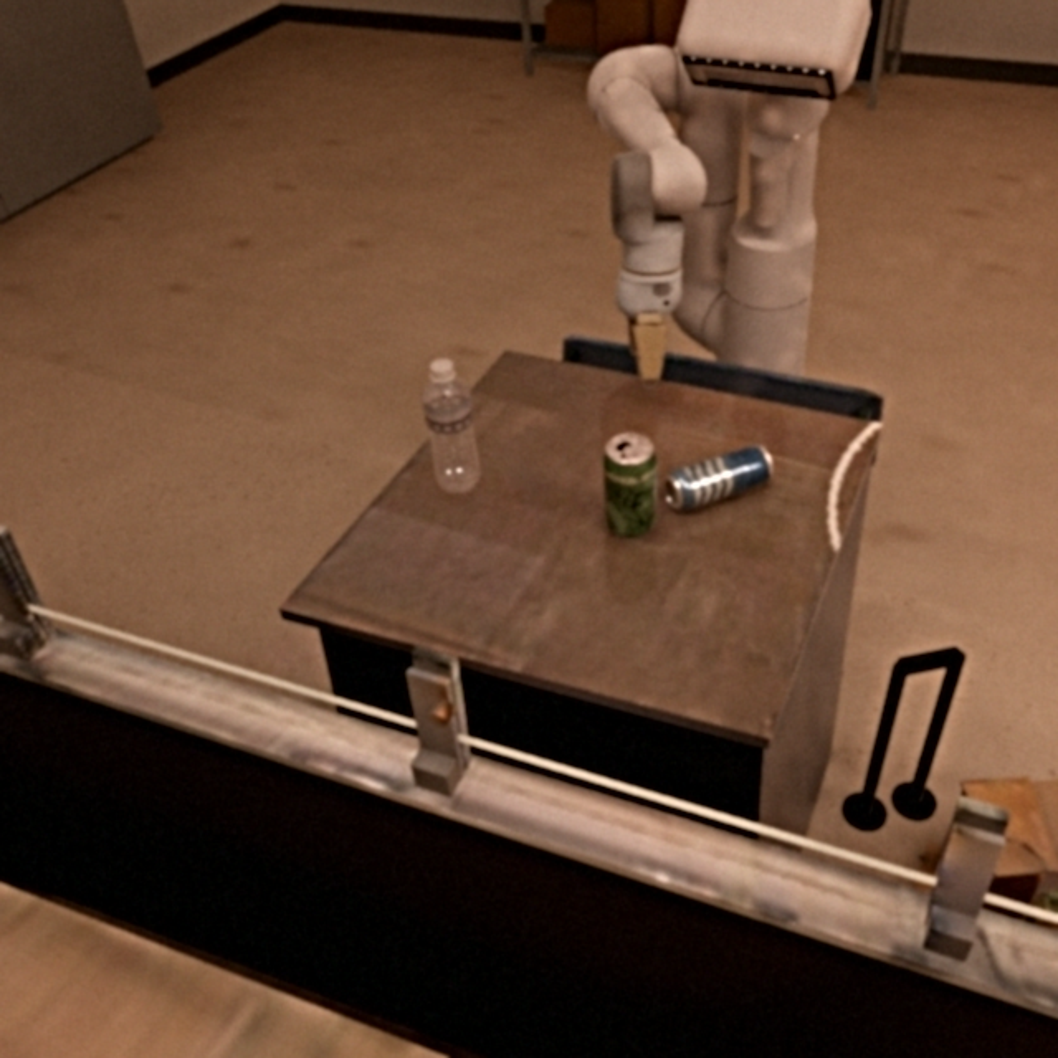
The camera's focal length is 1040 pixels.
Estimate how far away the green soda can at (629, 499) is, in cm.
132.3
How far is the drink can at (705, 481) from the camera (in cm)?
132.6
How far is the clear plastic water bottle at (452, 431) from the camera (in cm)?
136.2
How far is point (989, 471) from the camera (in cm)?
259.0
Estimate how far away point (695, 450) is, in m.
1.44
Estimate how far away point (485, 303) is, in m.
3.39
